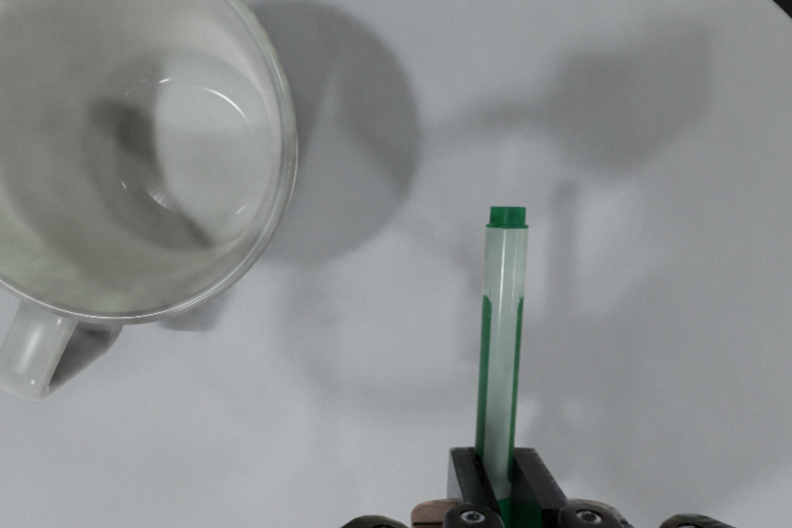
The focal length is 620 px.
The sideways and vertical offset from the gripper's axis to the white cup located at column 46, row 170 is 13.4 cm to the left and 8.5 cm up.
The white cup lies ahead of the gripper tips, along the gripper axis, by 4.4 cm.
